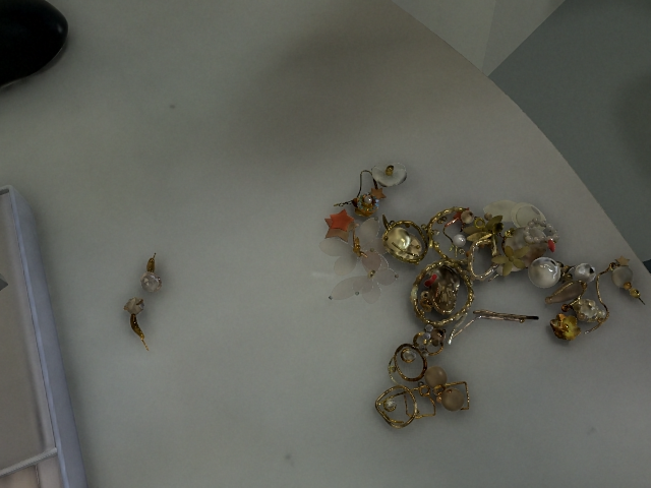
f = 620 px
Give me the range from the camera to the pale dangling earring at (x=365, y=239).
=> 34.6 cm
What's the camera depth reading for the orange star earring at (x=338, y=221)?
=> 35.2 cm
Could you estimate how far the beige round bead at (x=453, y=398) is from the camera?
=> 29.6 cm
